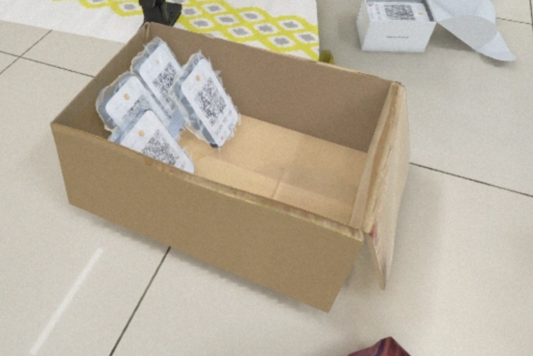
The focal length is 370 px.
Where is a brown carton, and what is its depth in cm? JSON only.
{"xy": [325, 129], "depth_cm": 72.0}
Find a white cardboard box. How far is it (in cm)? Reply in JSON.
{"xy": [479, 24], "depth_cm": 85.9}
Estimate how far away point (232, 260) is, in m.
0.55
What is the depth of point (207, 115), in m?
0.69
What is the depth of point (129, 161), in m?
0.52
